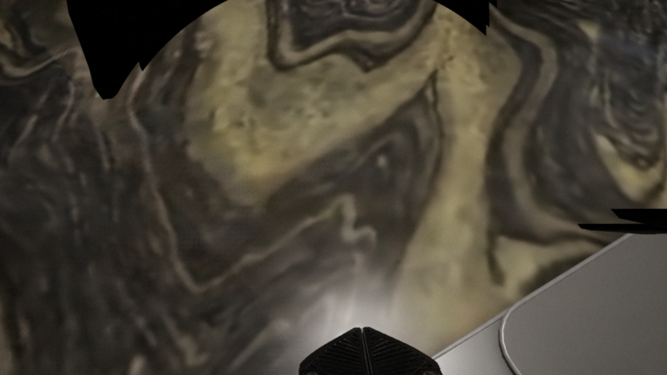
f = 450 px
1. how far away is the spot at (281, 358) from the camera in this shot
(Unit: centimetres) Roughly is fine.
21
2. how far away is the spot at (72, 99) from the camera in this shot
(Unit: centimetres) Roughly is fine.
29
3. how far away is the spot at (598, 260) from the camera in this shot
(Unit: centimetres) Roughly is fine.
23
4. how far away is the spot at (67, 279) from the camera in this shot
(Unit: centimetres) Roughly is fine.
23
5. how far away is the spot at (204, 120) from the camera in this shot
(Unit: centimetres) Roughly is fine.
28
